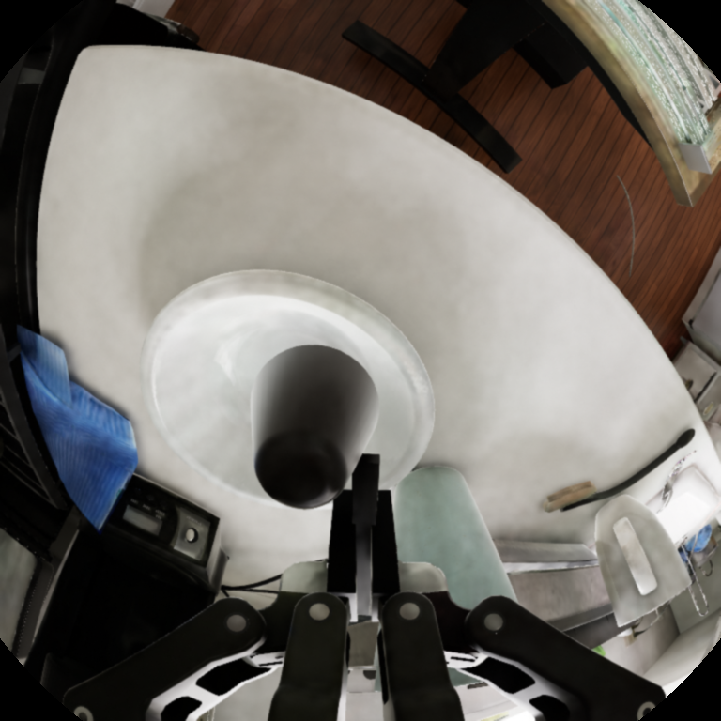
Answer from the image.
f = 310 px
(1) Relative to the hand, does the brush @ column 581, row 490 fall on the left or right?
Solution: right
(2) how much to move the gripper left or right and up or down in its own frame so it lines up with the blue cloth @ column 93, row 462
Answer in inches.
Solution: left: 9.5 inches, down: 3.0 inches
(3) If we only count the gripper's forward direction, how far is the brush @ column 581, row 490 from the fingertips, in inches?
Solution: 3.8 inches
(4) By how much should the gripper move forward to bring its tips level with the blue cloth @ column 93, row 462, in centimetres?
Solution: 8.0 centimetres
